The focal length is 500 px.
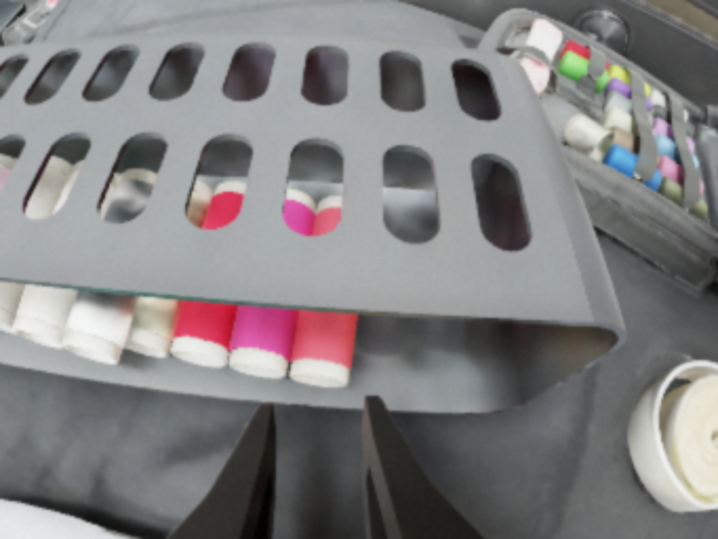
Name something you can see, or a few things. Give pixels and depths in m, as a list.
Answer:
- cream roll (687, 457): 0.131 m
- thread spool box (510, 297): 0.083 m

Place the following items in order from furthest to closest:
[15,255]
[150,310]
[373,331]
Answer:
[373,331]
[150,310]
[15,255]

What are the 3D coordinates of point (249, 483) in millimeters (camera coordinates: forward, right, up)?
(77, -18, -36)

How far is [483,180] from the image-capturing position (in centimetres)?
17.2

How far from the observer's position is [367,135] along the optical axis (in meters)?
0.100

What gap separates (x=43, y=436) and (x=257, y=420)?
0.098m

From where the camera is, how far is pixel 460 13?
0.250 meters

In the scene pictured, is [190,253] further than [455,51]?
No

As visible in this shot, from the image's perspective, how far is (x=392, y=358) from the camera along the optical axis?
15.3 centimetres

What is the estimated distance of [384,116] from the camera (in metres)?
0.104

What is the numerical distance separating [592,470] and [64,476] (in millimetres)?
176

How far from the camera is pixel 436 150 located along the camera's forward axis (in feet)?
0.327

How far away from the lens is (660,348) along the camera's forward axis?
16.5 centimetres

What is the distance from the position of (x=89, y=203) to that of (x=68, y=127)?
2.6cm

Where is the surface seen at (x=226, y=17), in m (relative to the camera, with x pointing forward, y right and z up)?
(0.219, -0.064, 0.125)

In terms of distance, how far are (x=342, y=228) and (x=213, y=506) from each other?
52mm

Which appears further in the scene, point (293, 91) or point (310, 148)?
point (310, 148)

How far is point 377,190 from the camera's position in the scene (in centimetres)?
9.2
